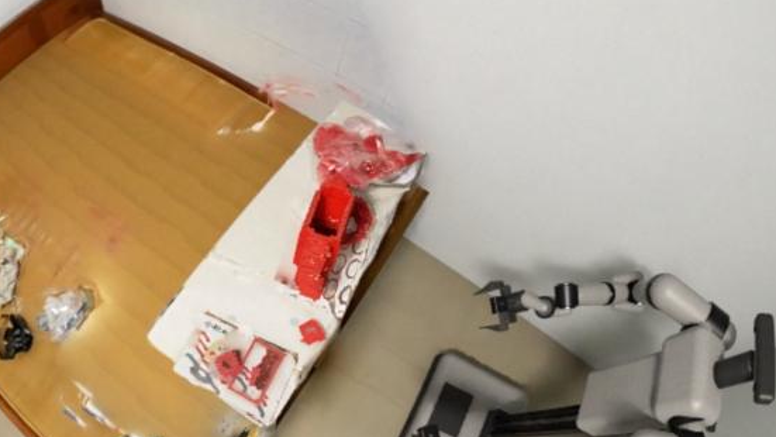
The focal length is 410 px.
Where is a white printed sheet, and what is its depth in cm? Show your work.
Location: (218, 331)
Edge pixels: (190, 335), (290, 394)
Apparent size = sqrt((290 - 190)^2 + (394 - 335)^2) = 116 px
Actual size: about 29.2 cm
Depth = focal length * actual size / apparent size = 410 * 29.2 / 116 = 103.2 cm
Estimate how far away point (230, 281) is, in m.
1.059
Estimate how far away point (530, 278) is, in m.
1.764
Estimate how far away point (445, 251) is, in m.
1.976
